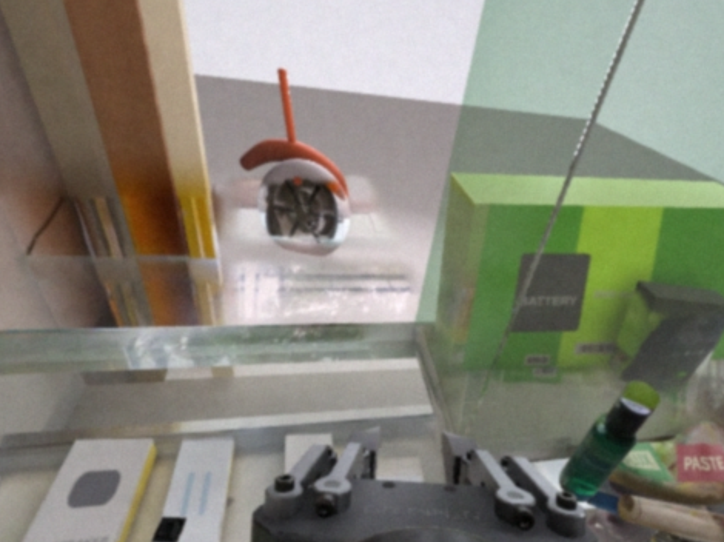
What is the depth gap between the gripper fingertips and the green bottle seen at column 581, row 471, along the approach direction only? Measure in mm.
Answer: 124 millimeters forward.
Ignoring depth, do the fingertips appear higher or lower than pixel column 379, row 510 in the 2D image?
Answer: In the 2D image, the fingertips appear higher than pixel column 379, row 510.
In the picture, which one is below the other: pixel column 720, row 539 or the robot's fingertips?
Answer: In the picture, pixel column 720, row 539 is below the robot's fingertips.
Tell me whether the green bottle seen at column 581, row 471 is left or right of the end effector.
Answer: Right.
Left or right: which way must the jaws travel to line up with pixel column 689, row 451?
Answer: Hmm, right.
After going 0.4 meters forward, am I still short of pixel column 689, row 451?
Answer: no
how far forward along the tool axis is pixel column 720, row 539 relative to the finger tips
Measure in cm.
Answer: Pixel column 720, row 539 is 10 centimeters ahead.
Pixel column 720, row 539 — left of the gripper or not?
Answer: no
